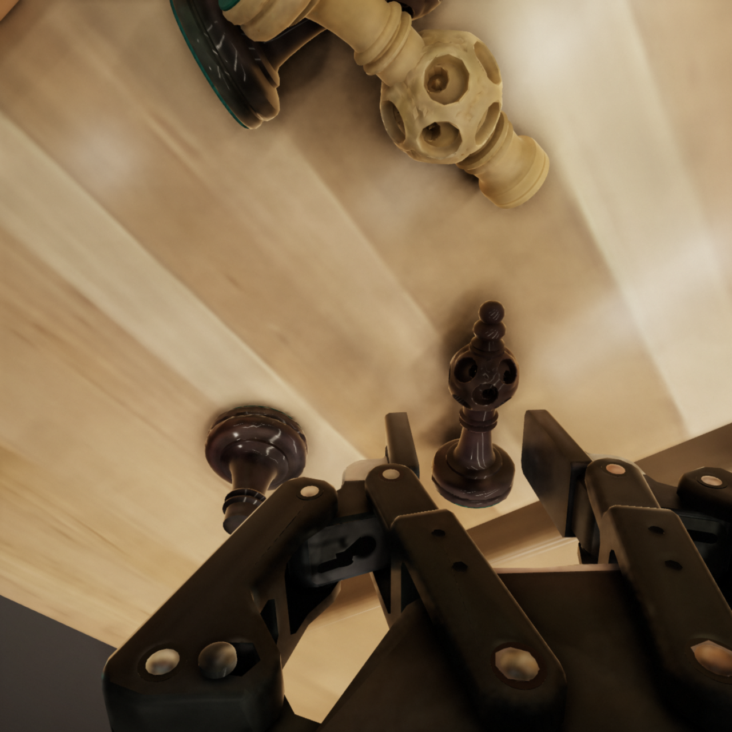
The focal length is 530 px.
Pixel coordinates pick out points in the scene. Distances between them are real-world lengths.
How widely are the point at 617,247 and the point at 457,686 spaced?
125 millimetres

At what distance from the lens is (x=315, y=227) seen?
145 millimetres

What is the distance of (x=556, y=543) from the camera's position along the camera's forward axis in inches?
9.37

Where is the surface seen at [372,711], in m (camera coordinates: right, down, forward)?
(0.001, 0.044, 0.068)

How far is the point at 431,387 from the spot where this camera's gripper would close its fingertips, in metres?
0.021

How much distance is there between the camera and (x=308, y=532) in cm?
10.6

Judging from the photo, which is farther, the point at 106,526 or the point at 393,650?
the point at 106,526

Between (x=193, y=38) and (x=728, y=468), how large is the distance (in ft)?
0.775

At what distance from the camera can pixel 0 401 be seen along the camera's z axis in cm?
18.3

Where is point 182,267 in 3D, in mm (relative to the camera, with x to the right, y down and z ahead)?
(-53, -28, 152)

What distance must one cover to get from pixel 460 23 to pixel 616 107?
1.69 inches

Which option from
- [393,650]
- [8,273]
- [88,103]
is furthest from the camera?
[8,273]

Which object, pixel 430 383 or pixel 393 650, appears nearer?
pixel 393 650

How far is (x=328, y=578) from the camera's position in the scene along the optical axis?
0.116 m

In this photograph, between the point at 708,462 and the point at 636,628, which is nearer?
the point at 636,628

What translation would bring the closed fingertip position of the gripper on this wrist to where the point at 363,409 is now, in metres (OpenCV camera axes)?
(-0.032, -0.007, 0.018)

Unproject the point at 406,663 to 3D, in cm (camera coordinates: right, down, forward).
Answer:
(0.6, 4.2, 7.5)

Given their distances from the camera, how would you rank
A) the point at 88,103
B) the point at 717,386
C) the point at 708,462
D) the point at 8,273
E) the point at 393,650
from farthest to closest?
the point at 708,462, the point at 717,386, the point at 8,273, the point at 88,103, the point at 393,650

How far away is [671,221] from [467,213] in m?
0.056

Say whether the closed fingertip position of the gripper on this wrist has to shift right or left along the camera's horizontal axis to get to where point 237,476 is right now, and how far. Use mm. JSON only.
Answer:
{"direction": "left", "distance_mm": 74}

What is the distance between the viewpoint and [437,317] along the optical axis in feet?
0.537

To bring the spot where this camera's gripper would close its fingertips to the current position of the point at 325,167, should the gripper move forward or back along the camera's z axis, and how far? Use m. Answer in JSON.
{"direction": "back", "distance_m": 0.033}

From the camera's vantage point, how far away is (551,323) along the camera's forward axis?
16.5 centimetres

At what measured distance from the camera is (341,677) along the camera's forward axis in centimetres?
31.8

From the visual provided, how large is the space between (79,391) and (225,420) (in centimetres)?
5.0

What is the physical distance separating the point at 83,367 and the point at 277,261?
7.7cm

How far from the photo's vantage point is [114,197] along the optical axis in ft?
0.459
